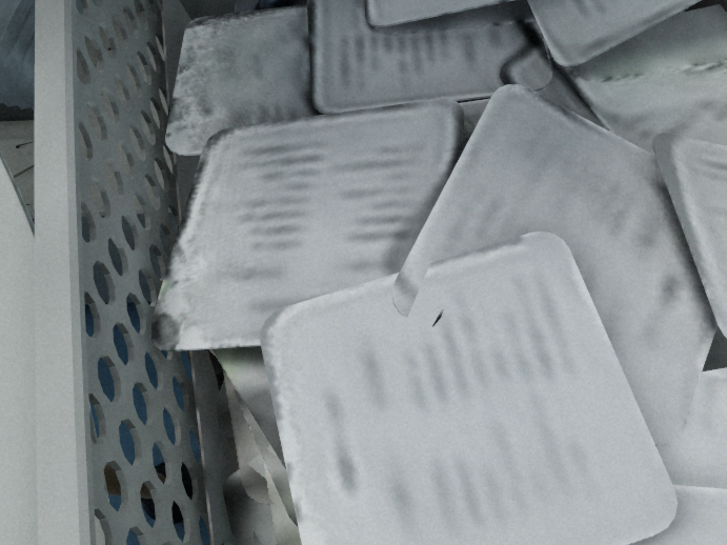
The point at (377, 255) lies at roughly 18.2 cm from the camera.
The camera sees the point at (597, 198) at a depth of 18.6 cm.
The depth of the point at (161, 221) is 21.6 cm.
Along the camera's viewing axis, the point at (235, 14) is 25.8 cm out.
As the crow flies, the point at (597, 198) to the point at (172, 410) is 10.3 cm.
In camera coordinates, the point at (661, 422) has a depth of 16.5 cm.
